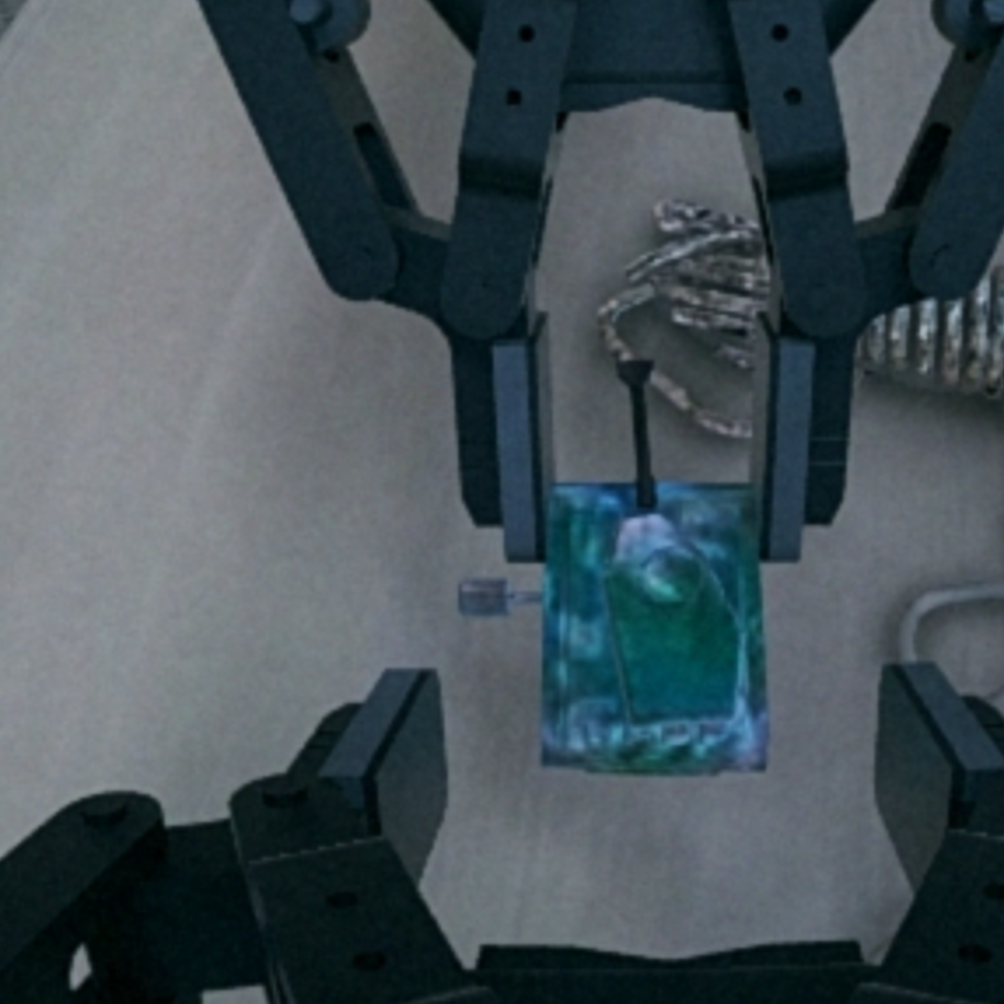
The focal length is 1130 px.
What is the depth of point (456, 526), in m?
0.307
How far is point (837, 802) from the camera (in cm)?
27.2
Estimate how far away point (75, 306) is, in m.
0.347
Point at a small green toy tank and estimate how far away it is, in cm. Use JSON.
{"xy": [676, 582], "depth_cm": 16.4}
